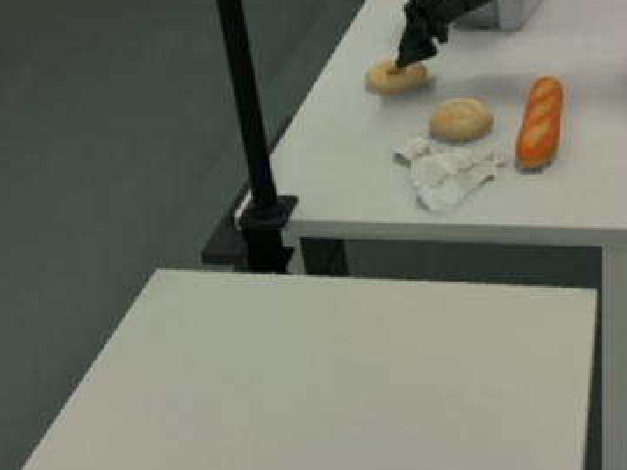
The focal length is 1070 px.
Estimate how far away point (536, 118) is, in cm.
166.0
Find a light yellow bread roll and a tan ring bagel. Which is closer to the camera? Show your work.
Light yellow bread roll: pixel (462, 116), depth ≈ 170.6 cm
Tan ring bagel: pixel (390, 81), depth ≈ 189.5 cm
Compare the depths: 170.6 < 189.5
Closer to the camera: light yellow bread roll
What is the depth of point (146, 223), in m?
3.175
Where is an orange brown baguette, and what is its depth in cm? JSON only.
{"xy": [543, 132], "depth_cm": 161.8}
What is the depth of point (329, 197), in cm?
162.2
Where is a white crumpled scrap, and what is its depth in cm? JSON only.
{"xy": [445, 174], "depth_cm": 159.8}
